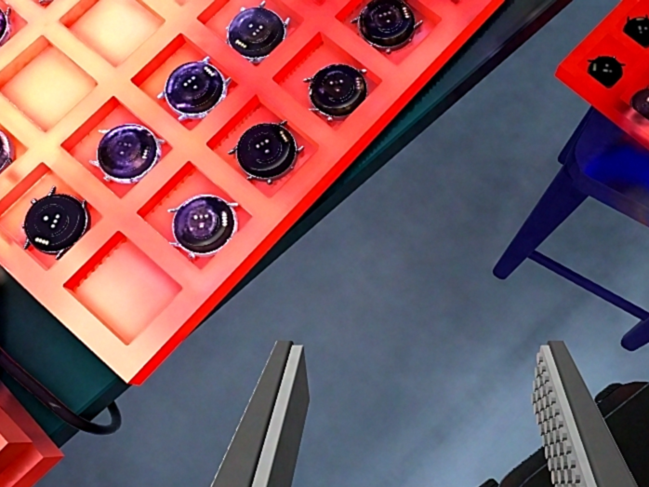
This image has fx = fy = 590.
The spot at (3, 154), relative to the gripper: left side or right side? left
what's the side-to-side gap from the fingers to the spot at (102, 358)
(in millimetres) 204 left
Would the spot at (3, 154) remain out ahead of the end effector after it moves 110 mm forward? yes
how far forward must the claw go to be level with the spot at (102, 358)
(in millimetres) 168
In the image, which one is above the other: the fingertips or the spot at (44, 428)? the fingertips
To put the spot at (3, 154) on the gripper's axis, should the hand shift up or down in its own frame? down
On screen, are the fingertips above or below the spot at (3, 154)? below
